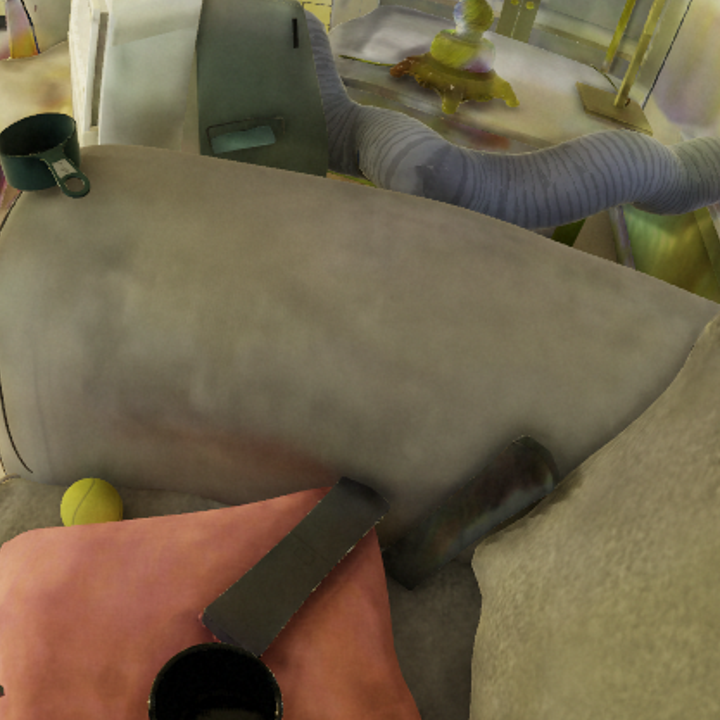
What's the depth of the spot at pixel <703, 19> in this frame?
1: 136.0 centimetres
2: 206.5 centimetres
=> 1
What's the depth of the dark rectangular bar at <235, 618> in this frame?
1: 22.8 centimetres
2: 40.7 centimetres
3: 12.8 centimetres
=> 2
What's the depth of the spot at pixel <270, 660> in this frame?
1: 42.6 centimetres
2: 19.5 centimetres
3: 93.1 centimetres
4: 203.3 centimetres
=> 1
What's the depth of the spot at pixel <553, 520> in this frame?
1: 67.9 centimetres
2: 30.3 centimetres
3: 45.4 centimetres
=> 3
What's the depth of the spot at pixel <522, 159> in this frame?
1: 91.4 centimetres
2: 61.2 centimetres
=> 1
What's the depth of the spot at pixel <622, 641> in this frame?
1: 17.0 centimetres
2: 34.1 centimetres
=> 2
